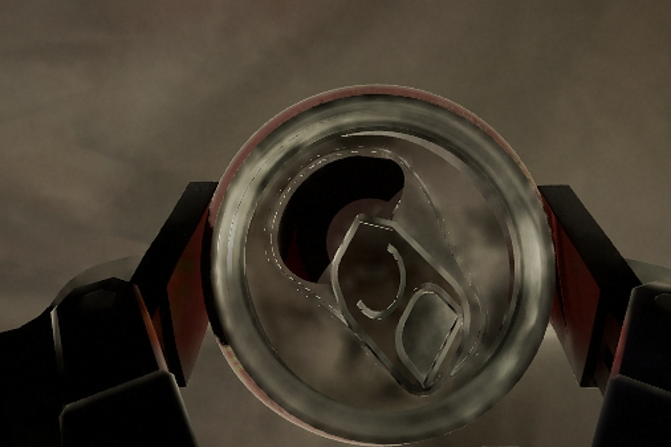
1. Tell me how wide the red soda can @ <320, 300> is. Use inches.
2.2 in
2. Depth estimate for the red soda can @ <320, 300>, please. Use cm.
9.1 cm
